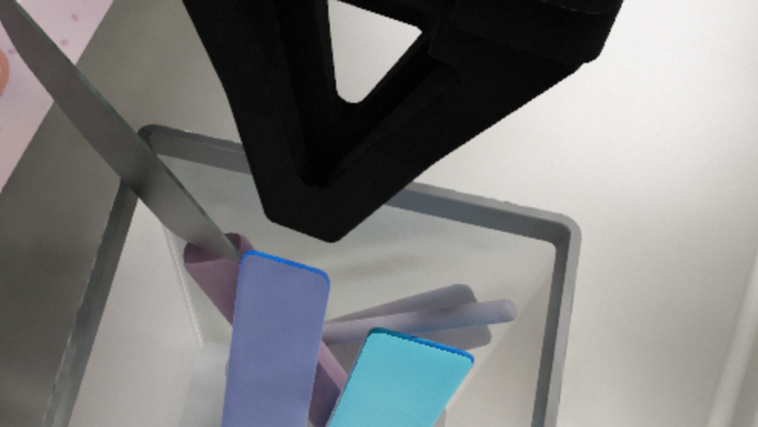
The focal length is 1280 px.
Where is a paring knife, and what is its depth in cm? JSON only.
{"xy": [220, 252], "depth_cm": 26.6}
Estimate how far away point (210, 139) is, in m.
0.275
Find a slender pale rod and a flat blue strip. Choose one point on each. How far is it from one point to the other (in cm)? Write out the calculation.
Slender pale rod: pixel (450, 320), depth ≈ 28.9 cm
Flat blue strip: pixel (269, 327), depth ≈ 27.4 cm
Gap in the image plane ≈ 4.2 cm
Depth gap = 28.9 - 27.4 = 1.5 cm
Straight-line distance = √(gap in the image plane² + depth gap²) = √(4.2² + 1.5²) = 4.5 cm
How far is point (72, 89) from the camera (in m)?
0.240
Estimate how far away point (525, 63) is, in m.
0.182
